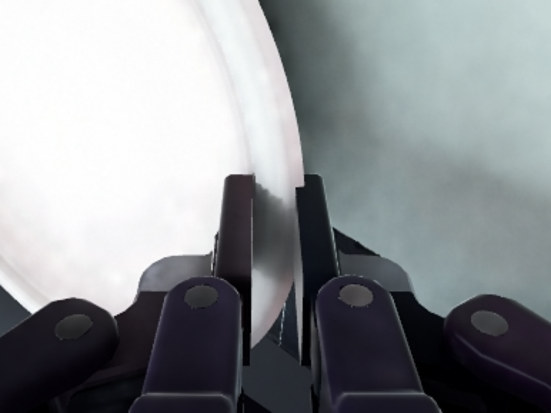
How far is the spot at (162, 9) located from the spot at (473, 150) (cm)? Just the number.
13.2
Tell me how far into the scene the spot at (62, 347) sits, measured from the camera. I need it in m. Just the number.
0.080
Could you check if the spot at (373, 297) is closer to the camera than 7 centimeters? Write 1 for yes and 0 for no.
0
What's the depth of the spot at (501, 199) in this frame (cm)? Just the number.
21.7
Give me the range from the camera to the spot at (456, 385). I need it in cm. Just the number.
8.6
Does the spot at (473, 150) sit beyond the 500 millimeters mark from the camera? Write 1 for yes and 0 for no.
0
